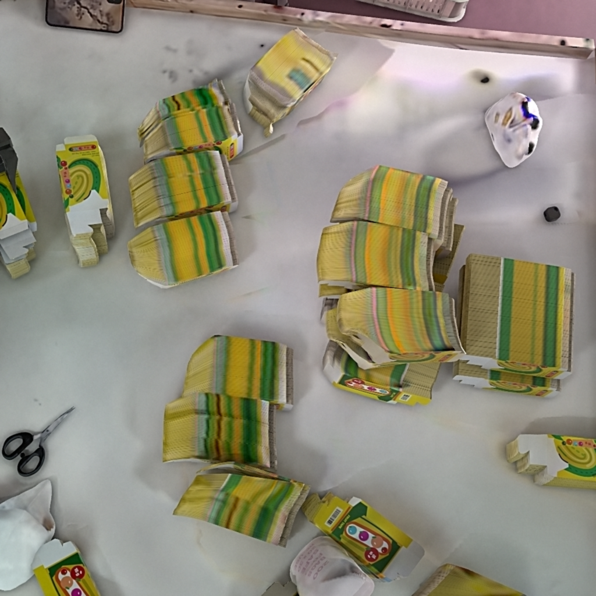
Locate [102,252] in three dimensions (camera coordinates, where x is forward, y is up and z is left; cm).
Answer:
(171.1, 8.0, 34.2)

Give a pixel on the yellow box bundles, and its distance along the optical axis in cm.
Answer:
(176, 450), 156.0 cm

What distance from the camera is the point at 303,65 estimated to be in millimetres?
1798

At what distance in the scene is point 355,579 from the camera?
1.427 meters

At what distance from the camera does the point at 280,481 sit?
1.563 metres

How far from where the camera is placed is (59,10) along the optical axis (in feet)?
6.019

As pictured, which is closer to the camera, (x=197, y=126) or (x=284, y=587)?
(x=284, y=587)

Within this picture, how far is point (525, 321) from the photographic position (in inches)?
63.59

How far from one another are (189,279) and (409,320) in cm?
39.0

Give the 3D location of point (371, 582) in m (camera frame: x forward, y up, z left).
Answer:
(1.431, -0.417, -0.107)

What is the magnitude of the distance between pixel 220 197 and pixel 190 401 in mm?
365

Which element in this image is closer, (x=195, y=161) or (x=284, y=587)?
(x=284, y=587)

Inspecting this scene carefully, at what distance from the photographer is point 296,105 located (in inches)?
72.24

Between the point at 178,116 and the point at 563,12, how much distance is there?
1.487 meters

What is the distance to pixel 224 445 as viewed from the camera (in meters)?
1.569

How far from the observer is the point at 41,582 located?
151.1cm

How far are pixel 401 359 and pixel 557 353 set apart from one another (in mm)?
270

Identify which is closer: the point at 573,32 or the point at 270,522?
the point at 270,522
